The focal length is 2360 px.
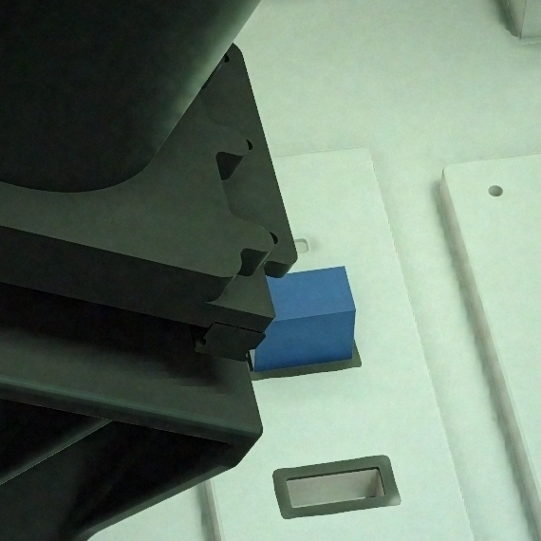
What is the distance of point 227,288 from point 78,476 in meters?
0.057

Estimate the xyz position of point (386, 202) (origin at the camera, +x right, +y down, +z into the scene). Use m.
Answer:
(0.027, -0.016, 0.540)

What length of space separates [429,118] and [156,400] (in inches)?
8.87

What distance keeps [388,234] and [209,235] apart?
18.7 centimetres

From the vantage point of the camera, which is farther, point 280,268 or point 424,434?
point 424,434

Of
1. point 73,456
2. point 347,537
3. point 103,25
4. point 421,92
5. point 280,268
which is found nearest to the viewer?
point 103,25

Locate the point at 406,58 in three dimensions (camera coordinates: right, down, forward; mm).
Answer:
(33, -51, 569)

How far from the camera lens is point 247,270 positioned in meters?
0.345

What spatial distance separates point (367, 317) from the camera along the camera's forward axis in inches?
19.96

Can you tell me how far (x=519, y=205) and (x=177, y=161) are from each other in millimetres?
195

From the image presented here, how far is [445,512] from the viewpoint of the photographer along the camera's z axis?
0.475 m

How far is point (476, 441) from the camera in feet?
1.631

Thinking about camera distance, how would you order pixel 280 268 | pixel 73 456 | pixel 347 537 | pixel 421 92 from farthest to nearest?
pixel 421 92, pixel 347 537, pixel 73 456, pixel 280 268

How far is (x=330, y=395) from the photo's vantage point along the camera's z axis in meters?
0.493

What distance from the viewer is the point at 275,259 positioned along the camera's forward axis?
35.2cm

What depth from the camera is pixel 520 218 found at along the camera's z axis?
52.6 centimetres

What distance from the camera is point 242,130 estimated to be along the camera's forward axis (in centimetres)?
37.0

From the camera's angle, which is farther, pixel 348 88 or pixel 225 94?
pixel 348 88

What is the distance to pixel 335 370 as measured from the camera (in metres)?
0.498

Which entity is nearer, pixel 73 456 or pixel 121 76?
pixel 121 76

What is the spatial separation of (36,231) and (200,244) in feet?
0.089

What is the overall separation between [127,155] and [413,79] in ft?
0.799

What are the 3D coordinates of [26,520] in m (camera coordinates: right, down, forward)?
(-0.040, 0.041, 0.390)
